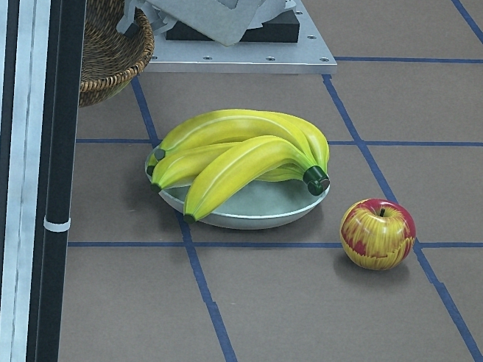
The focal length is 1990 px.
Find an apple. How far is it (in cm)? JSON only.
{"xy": [385, 230], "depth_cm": 201.9}
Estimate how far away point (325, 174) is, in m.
2.123
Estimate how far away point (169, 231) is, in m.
2.098
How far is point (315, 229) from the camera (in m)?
2.127
